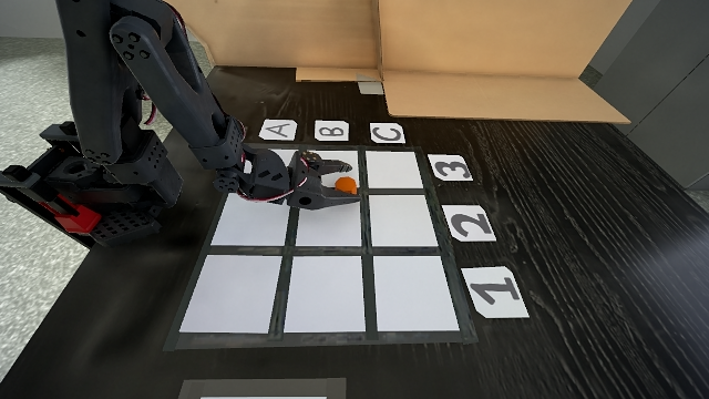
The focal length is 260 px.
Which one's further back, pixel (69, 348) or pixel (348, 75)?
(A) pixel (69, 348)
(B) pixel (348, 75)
B

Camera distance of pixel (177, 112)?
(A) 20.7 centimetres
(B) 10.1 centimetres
A

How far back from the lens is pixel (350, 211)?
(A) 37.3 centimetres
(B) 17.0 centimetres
A

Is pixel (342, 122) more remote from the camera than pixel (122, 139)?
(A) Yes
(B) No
A

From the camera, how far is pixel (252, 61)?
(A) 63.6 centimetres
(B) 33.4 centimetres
A

